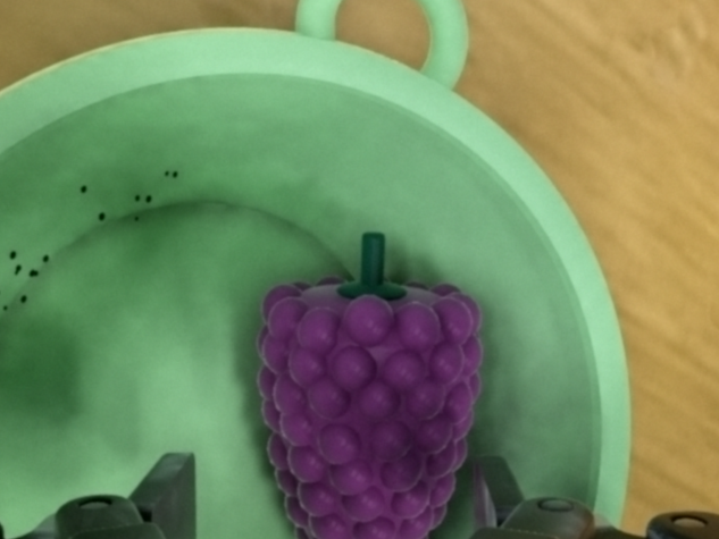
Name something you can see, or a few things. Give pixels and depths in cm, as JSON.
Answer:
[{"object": "purple grapes", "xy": [375, 372], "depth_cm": 19.0}]

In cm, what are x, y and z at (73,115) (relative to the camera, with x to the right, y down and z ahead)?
(-4.6, -2.5, 15.1)

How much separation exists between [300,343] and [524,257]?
0.050 meters

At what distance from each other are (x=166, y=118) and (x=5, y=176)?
32 mm

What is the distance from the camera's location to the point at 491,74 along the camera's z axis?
0.792 ft

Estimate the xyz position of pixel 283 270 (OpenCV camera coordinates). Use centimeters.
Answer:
(-1.8, 0.0, 22.1)

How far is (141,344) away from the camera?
8.26 inches

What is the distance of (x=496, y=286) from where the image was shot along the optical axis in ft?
0.689

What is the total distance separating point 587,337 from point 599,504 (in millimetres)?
35

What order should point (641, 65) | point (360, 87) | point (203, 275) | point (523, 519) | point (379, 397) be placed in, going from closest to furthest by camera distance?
point (523, 519) → point (360, 87) → point (379, 397) → point (203, 275) → point (641, 65)

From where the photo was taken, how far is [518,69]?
244 mm

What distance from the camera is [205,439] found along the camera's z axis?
0.217 meters

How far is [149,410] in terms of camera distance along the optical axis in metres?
0.212

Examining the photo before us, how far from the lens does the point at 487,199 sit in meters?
0.192

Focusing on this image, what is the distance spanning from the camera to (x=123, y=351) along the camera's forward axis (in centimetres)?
20.8

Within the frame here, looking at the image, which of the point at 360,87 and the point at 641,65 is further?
the point at 641,65

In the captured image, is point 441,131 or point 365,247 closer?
point 441,131

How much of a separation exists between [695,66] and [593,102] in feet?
0.120
